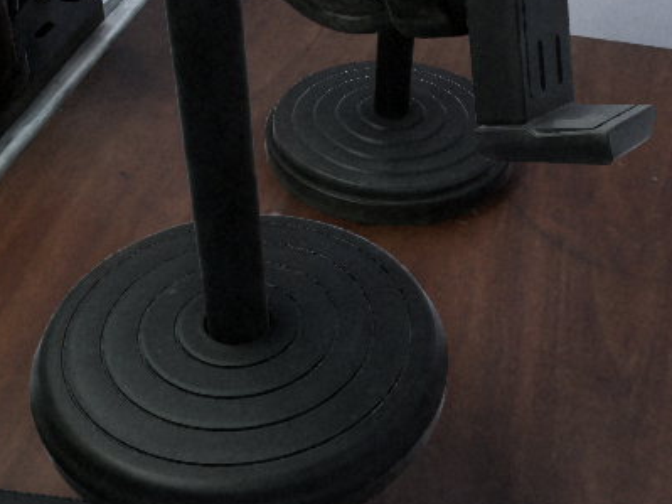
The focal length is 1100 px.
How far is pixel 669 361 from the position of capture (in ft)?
1.323

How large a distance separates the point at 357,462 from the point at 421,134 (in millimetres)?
236

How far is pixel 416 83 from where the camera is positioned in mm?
513

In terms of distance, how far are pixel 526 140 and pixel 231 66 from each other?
79 mm

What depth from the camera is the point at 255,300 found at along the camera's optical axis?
286 millimetres

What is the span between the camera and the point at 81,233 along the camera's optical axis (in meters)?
0.457

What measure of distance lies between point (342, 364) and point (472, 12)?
12.3 centimetres

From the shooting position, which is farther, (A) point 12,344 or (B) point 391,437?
(A) point 12,344

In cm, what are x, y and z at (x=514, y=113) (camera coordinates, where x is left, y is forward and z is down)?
(-3.1, 19.0, -2.4)

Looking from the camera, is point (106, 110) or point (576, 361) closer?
point (576, 361)

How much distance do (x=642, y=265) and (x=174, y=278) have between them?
21.6 cm

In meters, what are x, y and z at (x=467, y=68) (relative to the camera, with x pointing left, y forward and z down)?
(-0.068, 0.566, -0.095)

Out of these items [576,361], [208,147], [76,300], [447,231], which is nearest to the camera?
[208,147]

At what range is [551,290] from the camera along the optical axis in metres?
0.433

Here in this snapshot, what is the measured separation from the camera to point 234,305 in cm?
28.4

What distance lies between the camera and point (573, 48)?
584mm

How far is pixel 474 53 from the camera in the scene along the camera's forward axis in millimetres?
191
